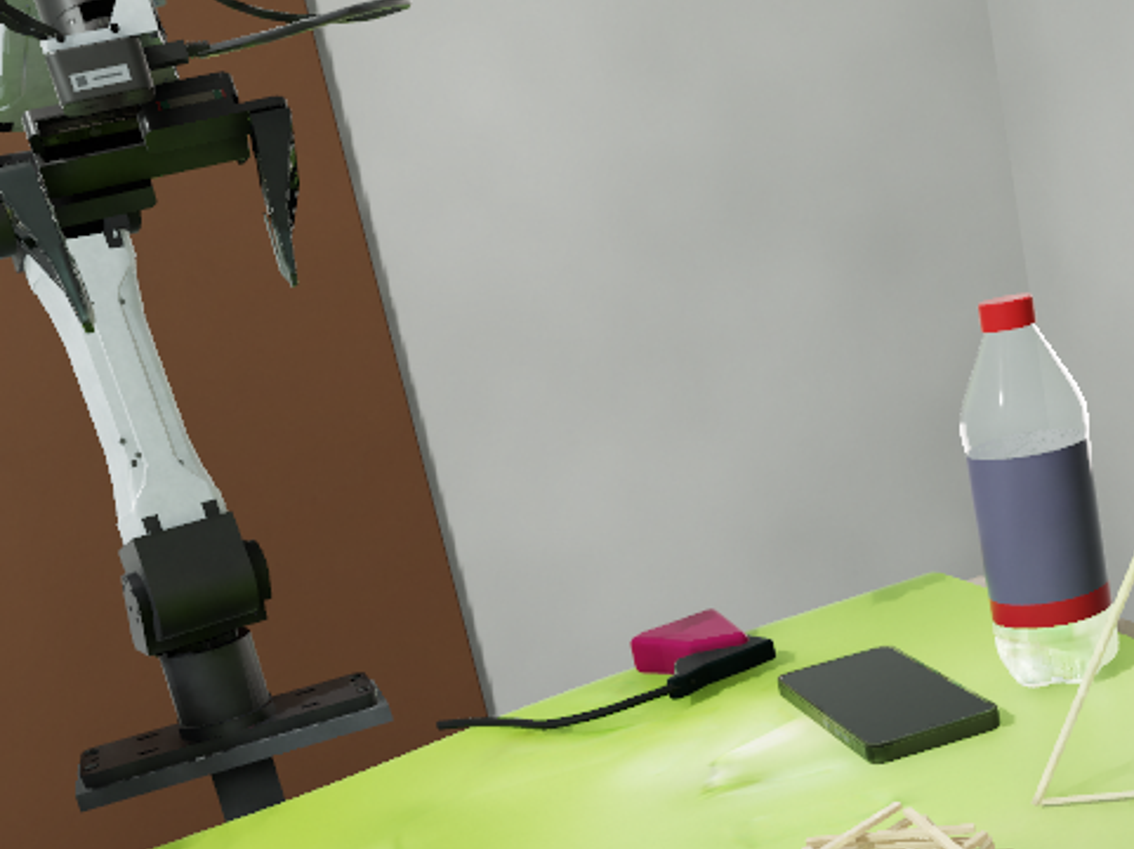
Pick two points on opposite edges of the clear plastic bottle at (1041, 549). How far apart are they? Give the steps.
Physical size ≈ 19.4 cm
Edge pixels: (1010, 330), (1060, 681)
Size in pixels = √((1060 − 1010)² + (681 − 330)²) = 355 px
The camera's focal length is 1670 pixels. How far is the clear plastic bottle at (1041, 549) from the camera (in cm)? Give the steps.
Distance = focal length × physical size / size in pixels = 1670 × 19.4 / 355 = 91.3 cm
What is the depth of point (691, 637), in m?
1.09
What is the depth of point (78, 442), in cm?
250.6
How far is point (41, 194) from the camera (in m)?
0.80
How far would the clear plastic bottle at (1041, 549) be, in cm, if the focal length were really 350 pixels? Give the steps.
Distance = focal length × physical size / size in pixels = 350 × 19.4 / 355 = 19.1 cm
